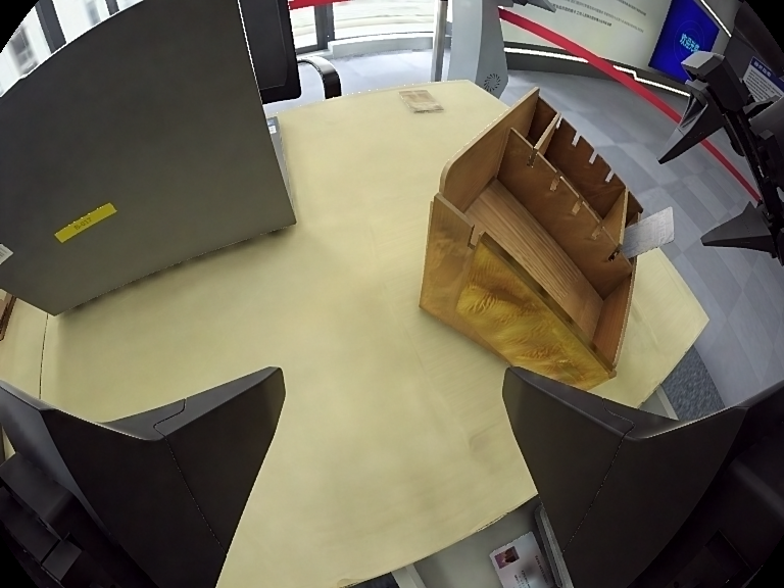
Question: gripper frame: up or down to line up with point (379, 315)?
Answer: down

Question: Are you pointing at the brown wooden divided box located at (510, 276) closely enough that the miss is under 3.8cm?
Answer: no

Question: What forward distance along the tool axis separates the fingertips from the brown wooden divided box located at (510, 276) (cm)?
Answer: roughly 7.7cm

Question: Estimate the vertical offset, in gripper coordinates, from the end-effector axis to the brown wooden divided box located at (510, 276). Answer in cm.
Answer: 2.1cm up

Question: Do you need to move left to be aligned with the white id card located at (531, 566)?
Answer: no

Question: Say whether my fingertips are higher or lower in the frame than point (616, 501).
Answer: higher

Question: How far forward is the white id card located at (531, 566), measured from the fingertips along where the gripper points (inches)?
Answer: roughly 2.9in

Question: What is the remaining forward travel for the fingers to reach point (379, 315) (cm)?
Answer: roughly 16.6cm

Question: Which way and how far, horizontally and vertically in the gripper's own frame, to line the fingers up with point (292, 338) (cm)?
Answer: 8.2cm to the left / 4.3cm down

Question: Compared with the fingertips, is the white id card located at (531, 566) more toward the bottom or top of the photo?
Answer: bottom

